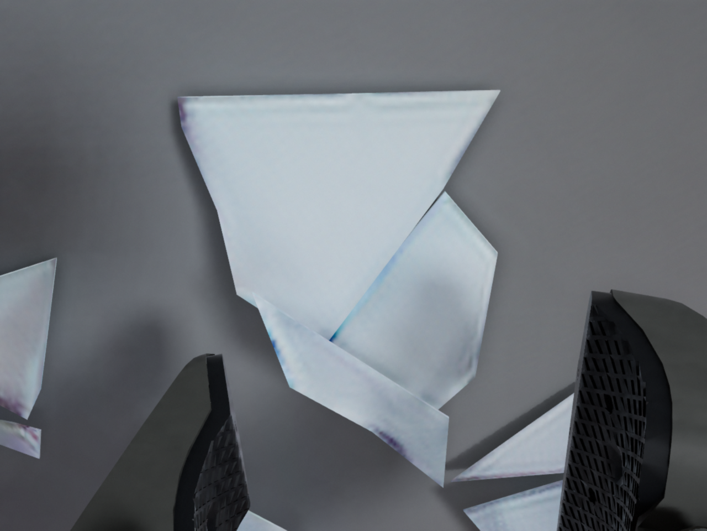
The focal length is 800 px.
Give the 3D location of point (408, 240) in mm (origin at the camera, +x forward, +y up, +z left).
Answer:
(151, 5, -10)

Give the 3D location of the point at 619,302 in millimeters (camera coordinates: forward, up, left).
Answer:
(96, -4, -32)

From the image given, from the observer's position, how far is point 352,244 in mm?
146

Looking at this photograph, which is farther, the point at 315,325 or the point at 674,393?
the point at 315,325

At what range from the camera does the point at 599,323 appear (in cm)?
9.6

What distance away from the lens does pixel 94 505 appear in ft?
0.329

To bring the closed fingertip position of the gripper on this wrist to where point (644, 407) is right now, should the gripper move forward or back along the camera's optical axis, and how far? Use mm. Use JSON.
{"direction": "back", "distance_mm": 46}

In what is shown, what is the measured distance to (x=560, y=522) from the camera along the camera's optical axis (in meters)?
0.124

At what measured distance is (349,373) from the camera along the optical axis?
0.458ft

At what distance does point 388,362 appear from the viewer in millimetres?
154

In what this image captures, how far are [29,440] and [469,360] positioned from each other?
9.5 centimetres

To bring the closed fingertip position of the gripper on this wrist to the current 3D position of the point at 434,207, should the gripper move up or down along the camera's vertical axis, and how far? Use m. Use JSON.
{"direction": "up", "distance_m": 0.026}

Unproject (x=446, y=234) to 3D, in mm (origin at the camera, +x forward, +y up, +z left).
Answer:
(152, 6, -17)

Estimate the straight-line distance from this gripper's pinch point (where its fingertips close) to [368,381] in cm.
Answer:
1.3

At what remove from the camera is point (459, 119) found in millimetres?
142

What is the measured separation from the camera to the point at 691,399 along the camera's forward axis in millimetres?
83

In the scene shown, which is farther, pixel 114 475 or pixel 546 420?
pixel 546 420

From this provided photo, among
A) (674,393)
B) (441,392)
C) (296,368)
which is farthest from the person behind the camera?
(441,392)

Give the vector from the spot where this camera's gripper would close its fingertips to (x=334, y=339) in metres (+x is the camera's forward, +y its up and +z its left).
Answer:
(0.020, 0.001, 0.011)

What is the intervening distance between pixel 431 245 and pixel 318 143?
2.9 centimetres

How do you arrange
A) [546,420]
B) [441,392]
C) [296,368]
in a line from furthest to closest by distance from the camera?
[546,420], [441,392], [296,368]

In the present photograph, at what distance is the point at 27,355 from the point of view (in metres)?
0.163

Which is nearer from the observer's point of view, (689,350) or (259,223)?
(689,350)

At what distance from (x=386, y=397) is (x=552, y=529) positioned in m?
0.078
